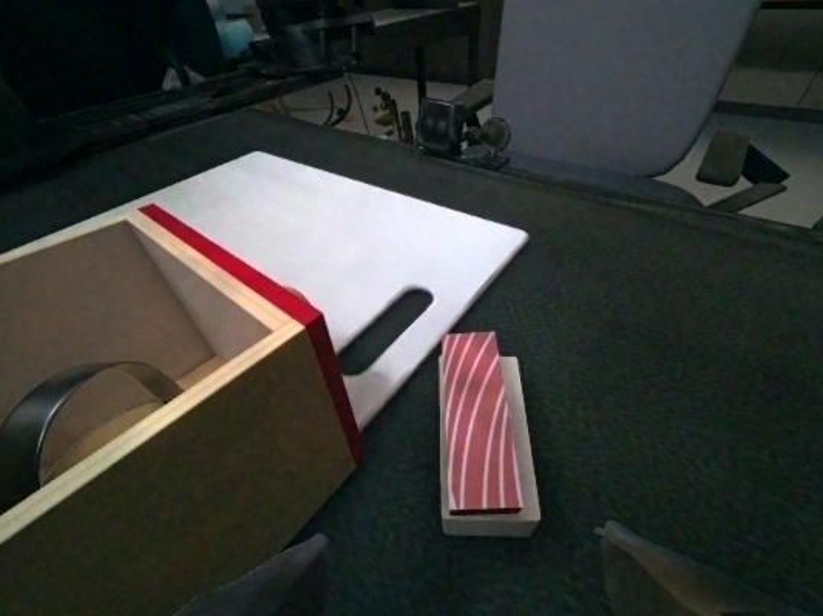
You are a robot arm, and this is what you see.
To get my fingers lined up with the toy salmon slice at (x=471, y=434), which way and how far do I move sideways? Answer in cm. right: 0.9
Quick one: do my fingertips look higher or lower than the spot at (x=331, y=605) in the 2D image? higher
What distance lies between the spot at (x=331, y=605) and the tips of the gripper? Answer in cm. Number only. 8.8
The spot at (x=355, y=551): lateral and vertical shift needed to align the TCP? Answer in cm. left: 3.5 / down: 5.5
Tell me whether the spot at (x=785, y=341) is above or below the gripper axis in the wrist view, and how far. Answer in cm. up: 1.0
